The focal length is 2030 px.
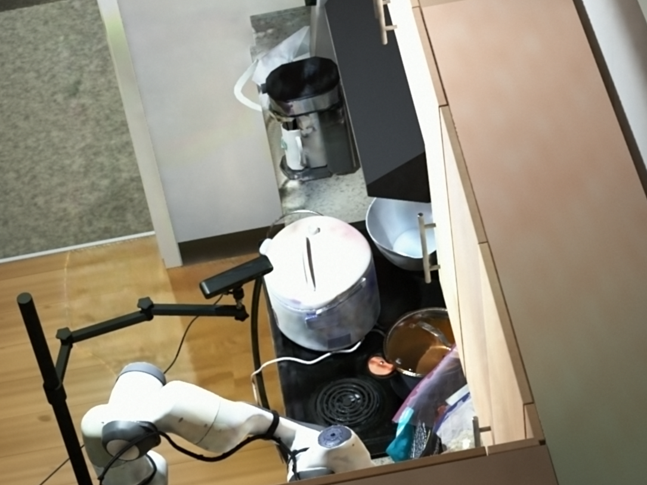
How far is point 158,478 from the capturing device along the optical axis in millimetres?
4391

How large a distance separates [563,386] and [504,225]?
37.9 centimetres

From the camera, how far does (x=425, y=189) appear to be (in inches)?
168.60

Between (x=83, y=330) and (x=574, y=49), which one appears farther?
(x=83, y=330)

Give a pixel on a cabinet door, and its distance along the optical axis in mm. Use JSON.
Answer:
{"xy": [507, 395], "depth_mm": 3436}

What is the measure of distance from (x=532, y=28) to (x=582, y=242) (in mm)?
576

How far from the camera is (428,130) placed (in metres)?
4.050

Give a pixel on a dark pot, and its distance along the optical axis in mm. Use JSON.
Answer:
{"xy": [386, 373], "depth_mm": 4821}

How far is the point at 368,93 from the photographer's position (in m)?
4.462

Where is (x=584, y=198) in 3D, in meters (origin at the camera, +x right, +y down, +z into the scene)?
(0.452, -0.076, 3.520)

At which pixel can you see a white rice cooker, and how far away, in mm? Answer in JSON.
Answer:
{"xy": [321, 245], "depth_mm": 4994}

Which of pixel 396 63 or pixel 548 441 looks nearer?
pixel 548 441

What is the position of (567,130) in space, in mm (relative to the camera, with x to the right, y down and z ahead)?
(437, -200, 3646)

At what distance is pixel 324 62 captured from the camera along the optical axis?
5456mm

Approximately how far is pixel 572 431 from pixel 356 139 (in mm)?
1400

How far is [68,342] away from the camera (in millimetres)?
4687

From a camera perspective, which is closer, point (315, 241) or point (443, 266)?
point (443, 266)

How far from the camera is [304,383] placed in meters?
5.041

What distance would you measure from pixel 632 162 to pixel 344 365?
5.377 feet

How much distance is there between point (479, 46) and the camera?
12.590ft
